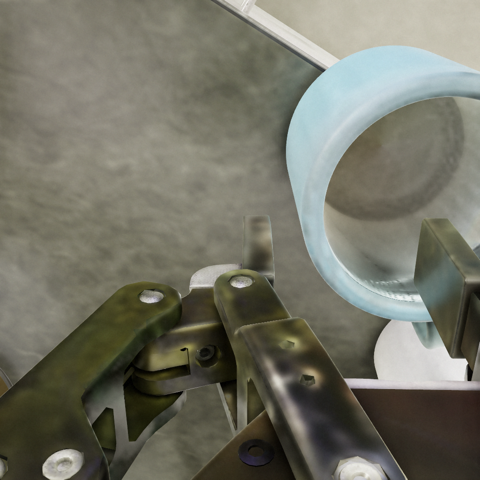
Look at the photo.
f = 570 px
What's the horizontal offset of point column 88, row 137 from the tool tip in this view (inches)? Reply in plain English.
3.9 inches to the left, approximately.

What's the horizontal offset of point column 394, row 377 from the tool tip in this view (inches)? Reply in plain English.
1.6 inches to the right, approximately.

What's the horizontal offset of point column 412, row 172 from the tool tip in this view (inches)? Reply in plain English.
1.8 inches to the right, approximately.

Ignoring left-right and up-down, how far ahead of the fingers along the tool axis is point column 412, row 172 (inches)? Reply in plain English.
Roughly 3.7 inches.

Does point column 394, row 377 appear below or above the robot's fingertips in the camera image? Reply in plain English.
Point column 394, row 377 appears below the robot's fingertips in the camera image.

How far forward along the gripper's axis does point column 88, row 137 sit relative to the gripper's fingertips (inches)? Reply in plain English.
Close to 3.9 inches.

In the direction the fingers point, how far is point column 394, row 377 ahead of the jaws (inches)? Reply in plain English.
Close to 2.5 inches.

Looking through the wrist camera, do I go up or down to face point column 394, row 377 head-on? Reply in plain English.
Down.

